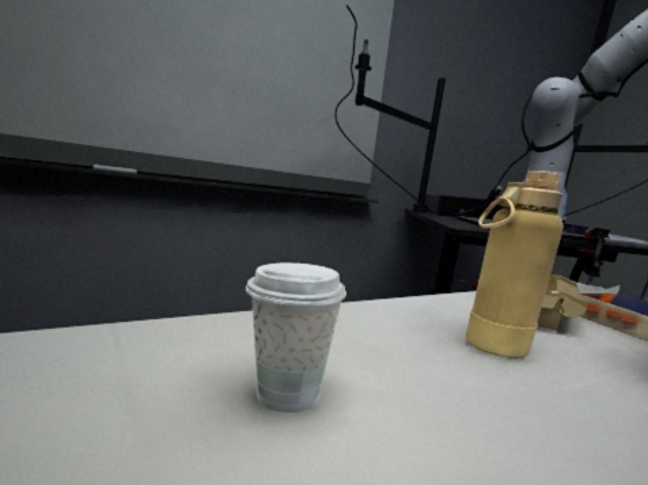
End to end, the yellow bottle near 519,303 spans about twenty-one centimetres.
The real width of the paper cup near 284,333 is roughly seven centimetres.
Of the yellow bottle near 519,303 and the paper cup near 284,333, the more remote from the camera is the yellow bottle.
